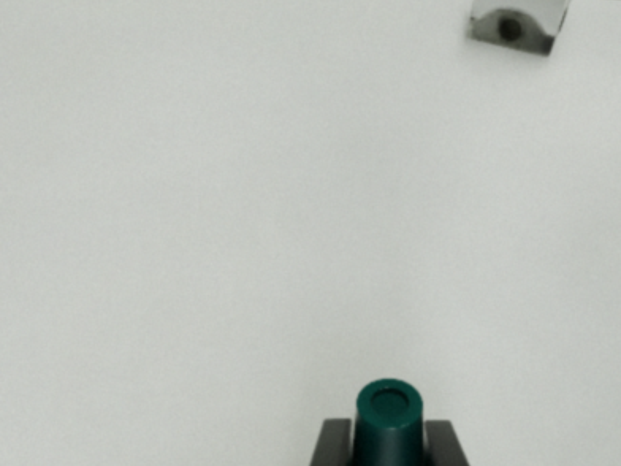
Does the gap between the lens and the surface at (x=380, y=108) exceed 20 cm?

yes

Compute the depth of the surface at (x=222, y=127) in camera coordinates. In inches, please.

roughly 16.5 in

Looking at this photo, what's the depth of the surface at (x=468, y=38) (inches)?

roughly 18.1 in

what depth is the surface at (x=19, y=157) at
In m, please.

roughly 0.424 m

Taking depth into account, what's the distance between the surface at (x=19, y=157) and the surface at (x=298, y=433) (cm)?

roughly 31.9 cm

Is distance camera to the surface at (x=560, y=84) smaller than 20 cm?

no

